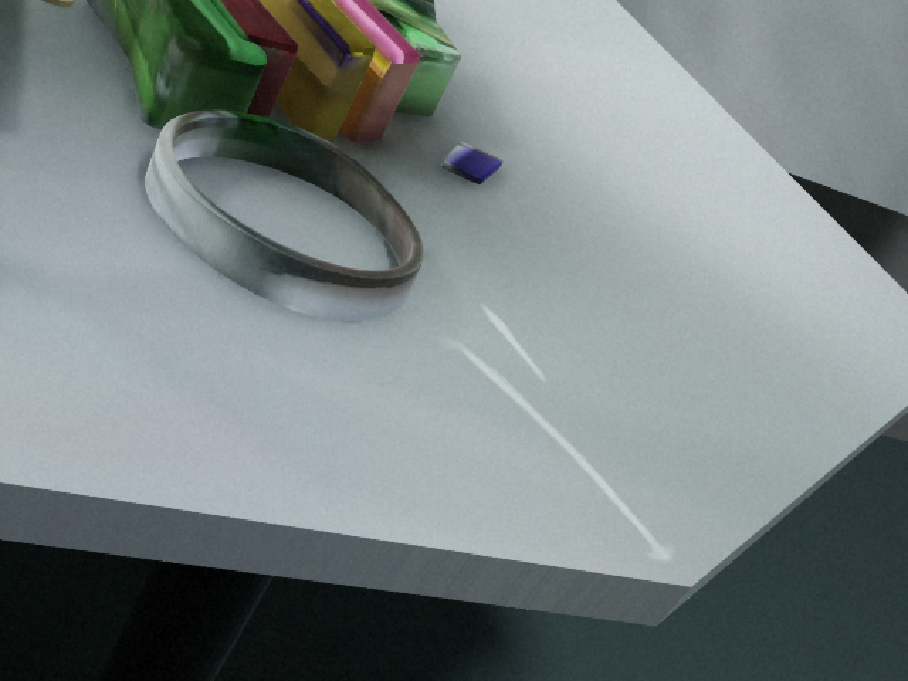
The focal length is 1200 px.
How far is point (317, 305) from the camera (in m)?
0.37
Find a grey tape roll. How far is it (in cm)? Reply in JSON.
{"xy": [334, 166], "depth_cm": 42.2}
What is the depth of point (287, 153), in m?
0.42
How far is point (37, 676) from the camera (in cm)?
74.3
